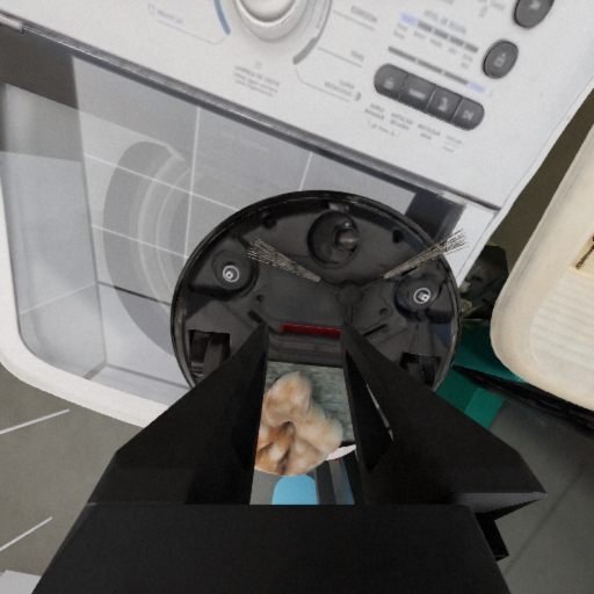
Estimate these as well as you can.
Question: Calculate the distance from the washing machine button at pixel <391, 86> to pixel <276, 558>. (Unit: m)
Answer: 0.289 m.

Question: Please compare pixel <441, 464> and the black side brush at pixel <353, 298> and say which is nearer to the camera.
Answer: Pixel <441, 464>.

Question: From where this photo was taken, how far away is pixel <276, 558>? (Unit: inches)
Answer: 1.3 in.

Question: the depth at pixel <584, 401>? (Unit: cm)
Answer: 25.8 cm.

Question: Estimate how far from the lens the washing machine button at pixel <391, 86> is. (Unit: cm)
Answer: 18.5 cm.

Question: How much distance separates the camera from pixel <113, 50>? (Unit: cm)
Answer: 18.7 cm.

